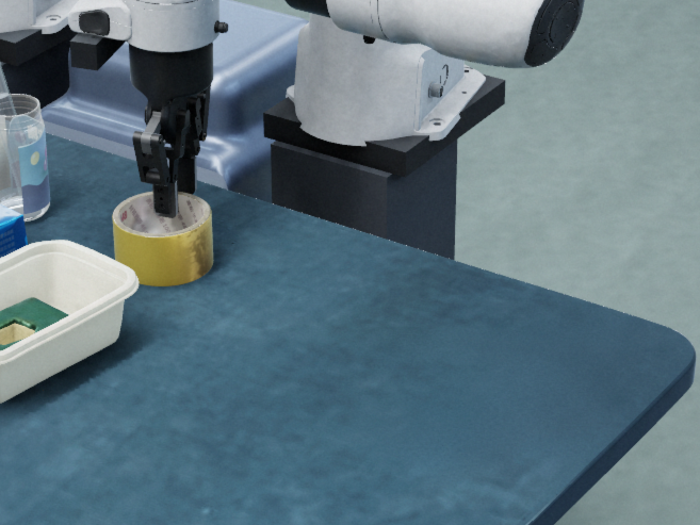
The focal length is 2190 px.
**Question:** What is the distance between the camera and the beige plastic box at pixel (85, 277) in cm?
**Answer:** 192 cm

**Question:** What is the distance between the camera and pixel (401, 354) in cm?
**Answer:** 189 cm

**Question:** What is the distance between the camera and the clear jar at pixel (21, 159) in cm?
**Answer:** 205 cm

